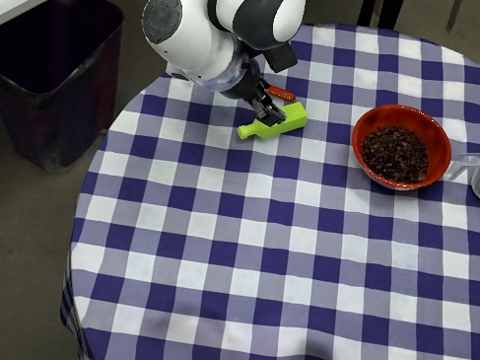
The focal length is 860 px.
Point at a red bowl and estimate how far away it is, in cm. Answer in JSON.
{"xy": [420, 119], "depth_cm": 145.3}
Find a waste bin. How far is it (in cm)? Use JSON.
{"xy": [58, 57], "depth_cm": 232.1}
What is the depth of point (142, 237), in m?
1.351
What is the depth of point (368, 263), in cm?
134.2
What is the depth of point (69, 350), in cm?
198.8
